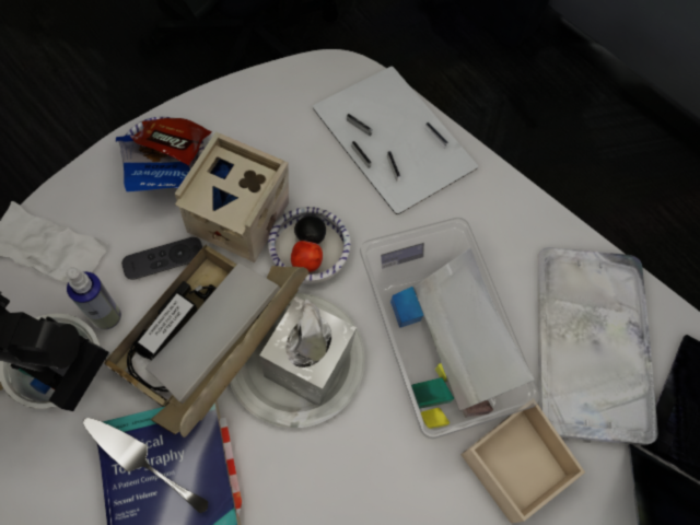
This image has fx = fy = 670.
Between the cardboard box at pixel [172, 417] and the spot at pixel [375, 361], the distance is 35.1 cm.
Of the small whiteboard at pixel [365, 97] and the cardboard box at pixel [172, 417], the camera is farther from the small whiteboard.
From where the picture was taken, the small wooden box at pixel [508, 459] is about 109.3 cm away.
For the spot at pixel [350, 467] versus the spot at pixel [352, 174], closer to the camera is the spot at pixel [350, 467].
In the real scene, the small wooden box at pixel [508, 459] and the small whiteboard at pixel [365, 97] are separated by 75.6 cm, point to point.
The distance of the spot at pixel [350, 467] from the spot at pixel [352, 174] is about 55.3 cm.
